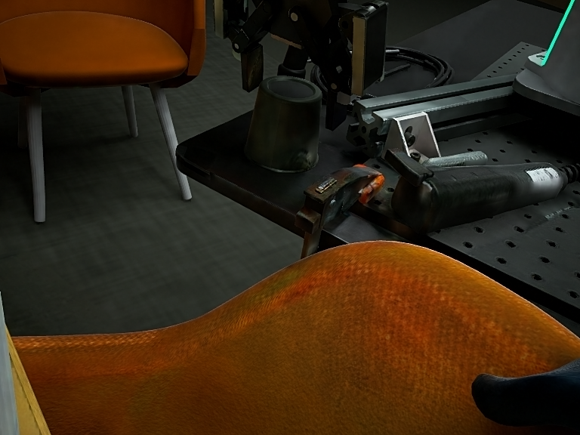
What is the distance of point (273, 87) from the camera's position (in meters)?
0.454

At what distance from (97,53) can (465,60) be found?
0.959m

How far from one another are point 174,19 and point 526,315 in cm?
149.1

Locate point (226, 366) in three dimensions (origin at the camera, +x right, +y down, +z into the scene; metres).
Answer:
(-0.047, 0.109, 0.400)

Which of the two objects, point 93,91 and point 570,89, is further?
point 93,91

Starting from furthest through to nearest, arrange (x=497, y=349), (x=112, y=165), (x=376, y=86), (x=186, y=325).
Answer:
(x=112, y=165) → (x=376, y=86) → (x=186, y=325) → (x=497, y=349)

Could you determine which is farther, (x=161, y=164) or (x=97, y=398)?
(x=161, y=164)

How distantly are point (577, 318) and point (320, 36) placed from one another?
26.3cm

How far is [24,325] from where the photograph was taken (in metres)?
1.235

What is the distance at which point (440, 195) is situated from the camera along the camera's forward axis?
38.4cm

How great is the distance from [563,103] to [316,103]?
0.250m

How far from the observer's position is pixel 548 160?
0.535 m

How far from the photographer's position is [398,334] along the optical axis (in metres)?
0.336

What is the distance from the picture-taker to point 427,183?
0.388 meters

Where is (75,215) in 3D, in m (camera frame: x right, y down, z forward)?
(-0.617, -0.005, 1.575)

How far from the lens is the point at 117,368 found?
0.409m

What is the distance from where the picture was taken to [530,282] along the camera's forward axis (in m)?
0.376
